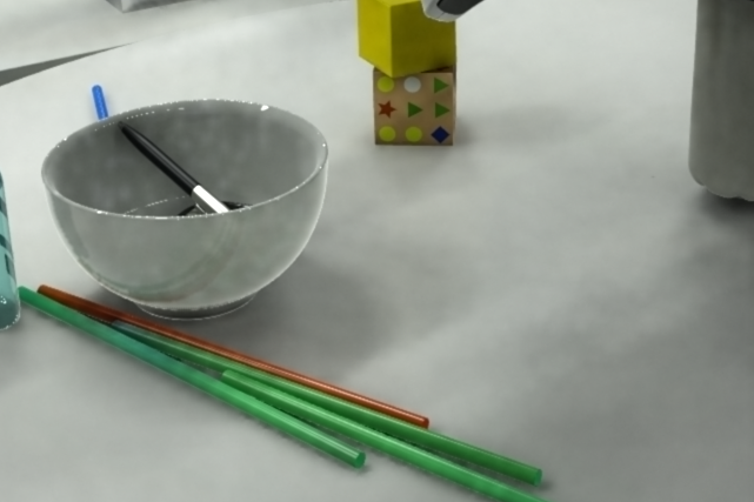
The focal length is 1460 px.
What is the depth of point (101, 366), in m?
0.75
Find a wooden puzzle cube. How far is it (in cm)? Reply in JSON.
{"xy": [428, 93], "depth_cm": 97.0}
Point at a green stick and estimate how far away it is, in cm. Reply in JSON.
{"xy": [469, 479], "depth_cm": 63.7}
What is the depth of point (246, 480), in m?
0.65
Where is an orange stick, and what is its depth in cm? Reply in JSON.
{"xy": [375, 406], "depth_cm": 69.0}
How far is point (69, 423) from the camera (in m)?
0.70
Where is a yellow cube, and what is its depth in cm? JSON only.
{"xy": [415, 47], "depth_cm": 95.5}
